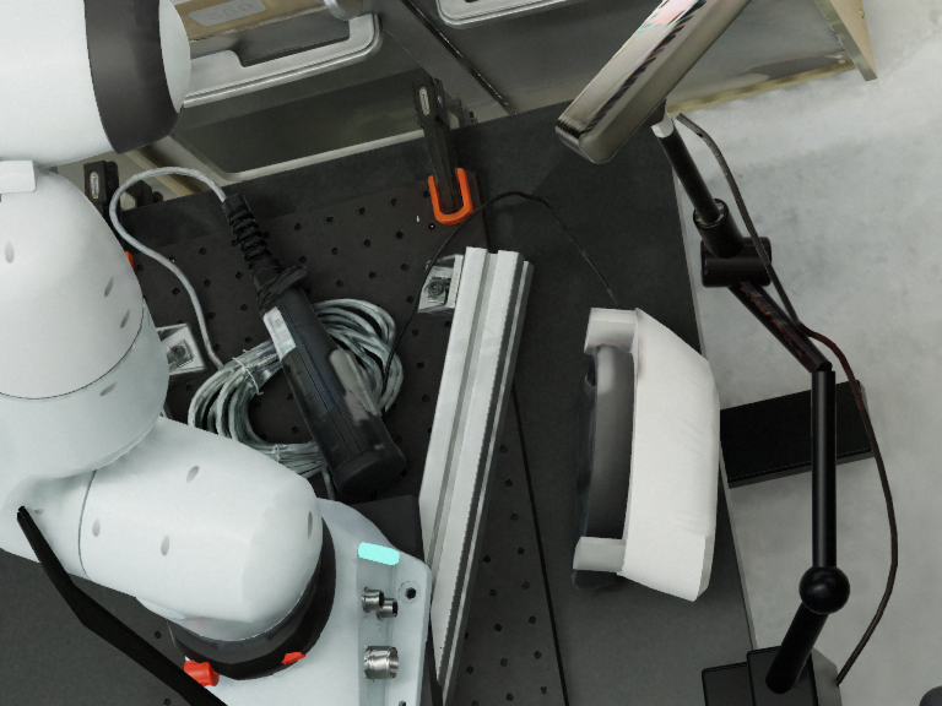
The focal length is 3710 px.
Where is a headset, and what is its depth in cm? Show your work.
Location: (667, 467)
Endpoints: (642, 584), (652, 318)
Size in the image = √((652 − 642)² + (584 − 318)²) = 266 px
Real size ≈ 18.0 cm
Depth = focal length × real size / size in the image = 3710 × 18.0 / 266 = 251.1 cm
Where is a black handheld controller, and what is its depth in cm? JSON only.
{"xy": [347, 441], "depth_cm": 261.0}
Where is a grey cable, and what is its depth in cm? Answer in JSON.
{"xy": [247, 370], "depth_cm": 267.9}
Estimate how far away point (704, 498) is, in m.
2.459
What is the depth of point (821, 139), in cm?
338.4
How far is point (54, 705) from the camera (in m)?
2.701
